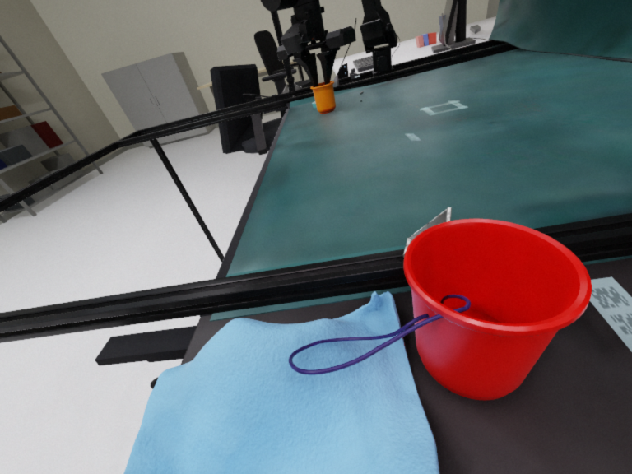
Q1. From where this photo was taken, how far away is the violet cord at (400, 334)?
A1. It's roughly 3.8 in from the lens.

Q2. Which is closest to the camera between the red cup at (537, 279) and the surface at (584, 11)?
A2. It's the red cup at (537, 279).

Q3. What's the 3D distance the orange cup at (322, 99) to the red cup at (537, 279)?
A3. Somewhere around 25.4 in.

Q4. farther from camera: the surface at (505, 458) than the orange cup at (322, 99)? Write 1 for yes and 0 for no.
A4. 0

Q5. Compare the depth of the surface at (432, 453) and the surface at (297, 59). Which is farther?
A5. That would be the surface at (297, 59).

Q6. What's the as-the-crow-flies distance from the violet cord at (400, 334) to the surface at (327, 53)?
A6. I get 25.1 in.

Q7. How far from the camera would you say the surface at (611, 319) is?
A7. I'd estimate 4.8 in.

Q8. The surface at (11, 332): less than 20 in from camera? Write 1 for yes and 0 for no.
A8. 1

